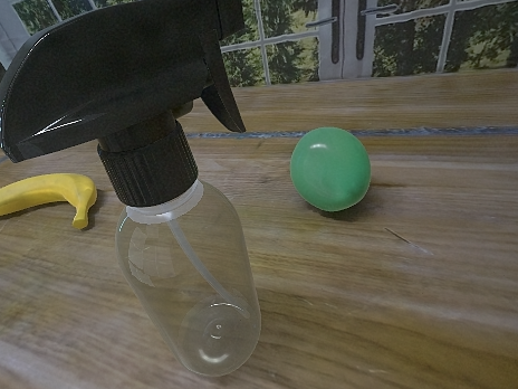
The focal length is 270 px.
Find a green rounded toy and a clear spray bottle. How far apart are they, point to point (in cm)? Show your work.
Green rounded toy: pixel (323, 153), depth: about 22.3 cm
Clear spray bottle: pixel (189, 284), depth: about 10.2 cm
Offset in the image plane: about 11.2 cm
Depth offset = 22.3 - 10.2 = 12.1 cm
Total distance = sqrt(offset in the image plane^2 + depth offset^2) = sqrt(11.2^2 + 12.1^2) = 16.5 cm
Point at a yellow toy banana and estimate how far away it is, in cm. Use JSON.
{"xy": [86, 197], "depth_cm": 31.1}
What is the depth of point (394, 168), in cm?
29.4
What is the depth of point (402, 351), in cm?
15.4
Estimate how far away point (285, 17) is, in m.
0.544
